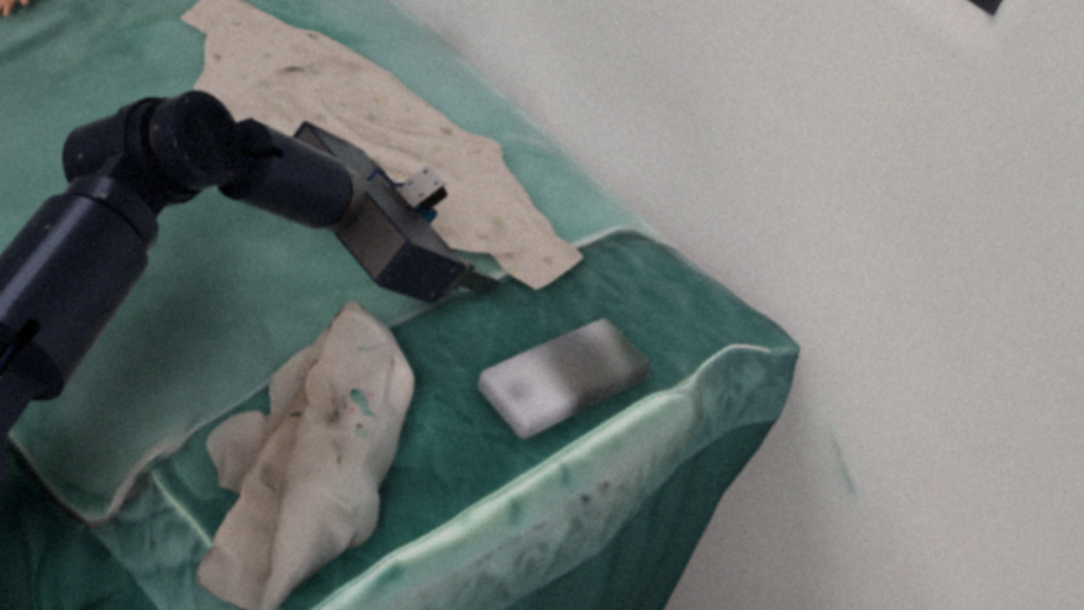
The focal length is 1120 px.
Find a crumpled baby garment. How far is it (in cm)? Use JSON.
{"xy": [350, 397], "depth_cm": 86.5}
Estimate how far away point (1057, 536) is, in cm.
100.0
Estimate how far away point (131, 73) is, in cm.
117.3
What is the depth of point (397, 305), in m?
1.036
